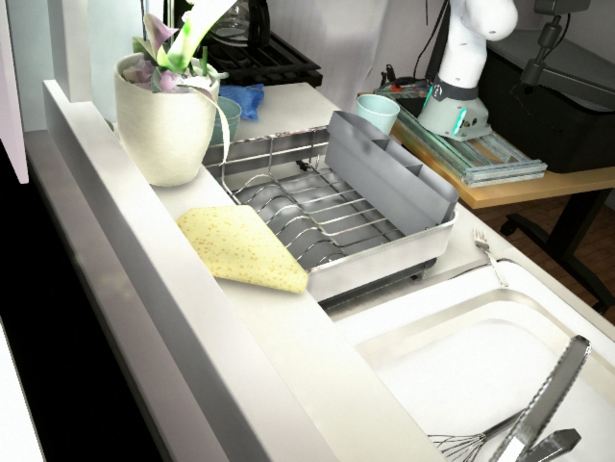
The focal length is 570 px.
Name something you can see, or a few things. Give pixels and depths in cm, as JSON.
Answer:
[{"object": "fork", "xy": [503, 279], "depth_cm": 94.5}, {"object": "metal whisk", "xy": [509, 422], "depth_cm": 93.4}, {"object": "cutlery caddy", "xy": [418, 198], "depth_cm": 89.7}, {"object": "stove grates", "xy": [306, 64], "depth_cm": 150.9}, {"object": "potted orchid", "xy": [155, 135], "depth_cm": 51.5}, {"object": "yellow sponge", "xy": [238, 256], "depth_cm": 47.4}]

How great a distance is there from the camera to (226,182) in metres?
1.067

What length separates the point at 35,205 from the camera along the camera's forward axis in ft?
2.256

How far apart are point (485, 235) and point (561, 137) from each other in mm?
654

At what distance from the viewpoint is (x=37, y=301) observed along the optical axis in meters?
0.881

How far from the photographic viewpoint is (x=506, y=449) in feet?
1.923

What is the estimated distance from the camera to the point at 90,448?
0.737 metres

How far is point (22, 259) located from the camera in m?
0.935

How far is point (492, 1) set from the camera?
1.348 m

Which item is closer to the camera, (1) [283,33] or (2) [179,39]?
(2) [179,39]

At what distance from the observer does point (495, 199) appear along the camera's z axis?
4.838 ft

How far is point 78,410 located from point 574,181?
1415mm

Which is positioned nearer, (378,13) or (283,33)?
(283,33)

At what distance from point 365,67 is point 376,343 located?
7.156ft

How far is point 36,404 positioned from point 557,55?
178.7 cm

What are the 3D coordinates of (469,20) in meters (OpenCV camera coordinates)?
(0.401, -0.520, 1.412)

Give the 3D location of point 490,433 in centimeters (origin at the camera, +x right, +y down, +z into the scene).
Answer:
(29.0, 32.1, 90.5)

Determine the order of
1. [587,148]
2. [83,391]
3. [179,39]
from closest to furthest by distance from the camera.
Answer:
[179,39] < [83,391] < [587,148]
